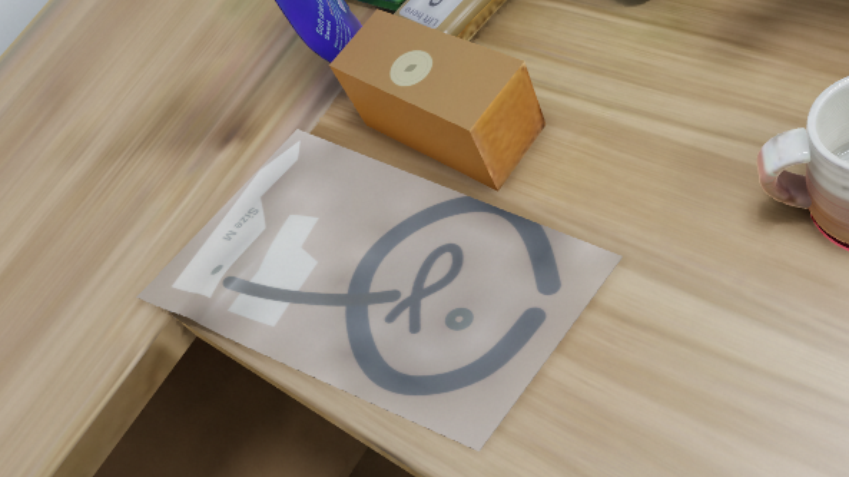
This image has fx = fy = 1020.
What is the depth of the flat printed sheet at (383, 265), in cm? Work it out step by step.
Actual span ≈ 17.6 cm
Edge pixels: (330, 385), (423, 178)
Span in the image = √((423 - 330)² + (385 - 178)²) = 227 px
Distance from the camera = focal length · actual span / span in the image = 1020 · 17.6 / 227 = 79.1 cm
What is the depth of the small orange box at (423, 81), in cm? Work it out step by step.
Actual span ≈ 16.2 cm
Edge pixels: (347, 43), (535, 138)
Span in the image = √((535 - 347)² + (138 - 43)²) = 211 px
Distance from the camera = focal length · actual span / span in the image = 1020 · 16.2 / 211 = 78.3 cm
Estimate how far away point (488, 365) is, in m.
0.683
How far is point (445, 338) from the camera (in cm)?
70.7
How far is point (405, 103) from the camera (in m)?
0.742
